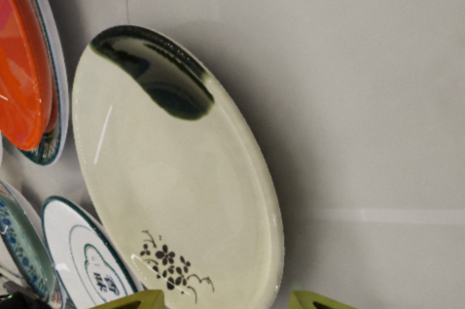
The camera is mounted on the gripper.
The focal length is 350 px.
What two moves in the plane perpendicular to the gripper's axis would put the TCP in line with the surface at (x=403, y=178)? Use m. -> Right: 0.055 meters / up: 0.027 meters.
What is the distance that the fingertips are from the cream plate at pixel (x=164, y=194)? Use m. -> Approximately 0.103 meters.
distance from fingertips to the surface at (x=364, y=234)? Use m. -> Approximately 0.056 meters.
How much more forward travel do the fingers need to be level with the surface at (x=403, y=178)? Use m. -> Approximately 0.022 meters.
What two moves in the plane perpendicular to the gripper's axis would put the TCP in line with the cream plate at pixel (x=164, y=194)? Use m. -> Left: 0.035 meters / down: 0.018 meters.
